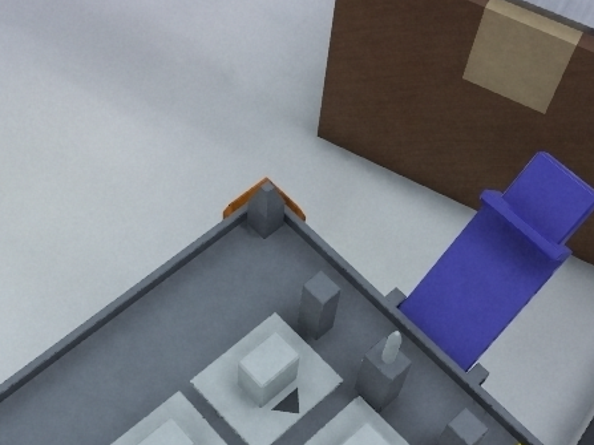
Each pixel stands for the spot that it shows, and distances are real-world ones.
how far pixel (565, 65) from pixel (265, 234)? 148 mm
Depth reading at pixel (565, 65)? 362 mm
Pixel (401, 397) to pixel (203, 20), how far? 303 mm
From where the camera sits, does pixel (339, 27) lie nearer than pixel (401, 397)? No
